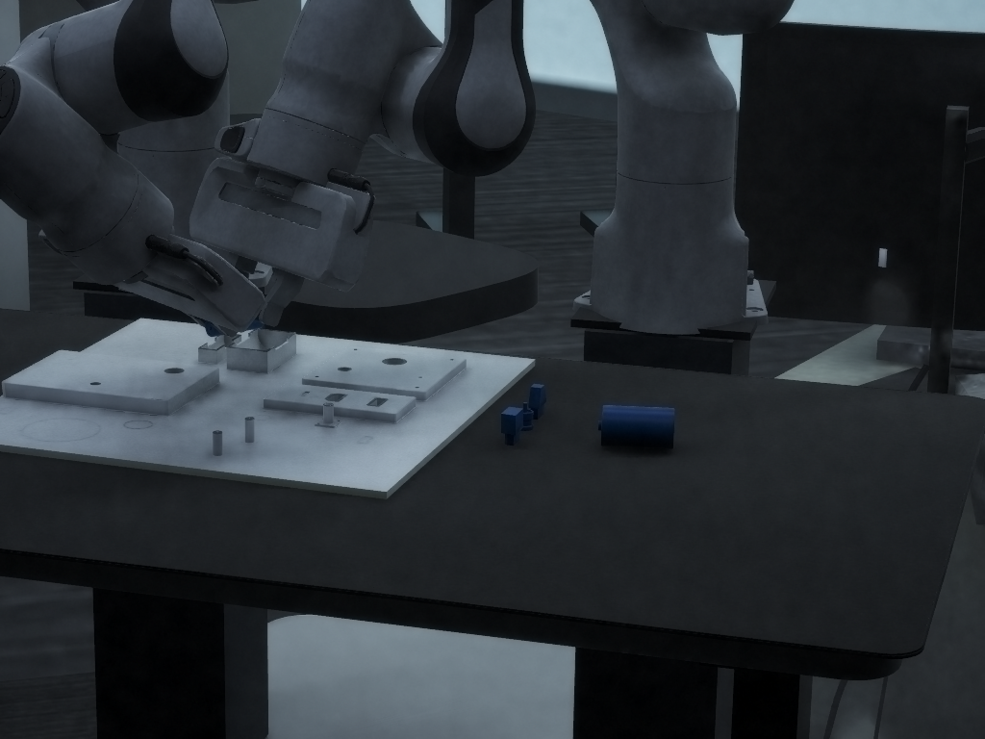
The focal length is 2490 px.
[INFO] the thick blue cylinder at 627,431 aperture needed: 3 centimeters
[INFO] true length of the thick blue cylinder at 627,431: 6 centimeters
[INFO] lens-to-thick blue cylinder at 627,431 distance: 198 centimeters
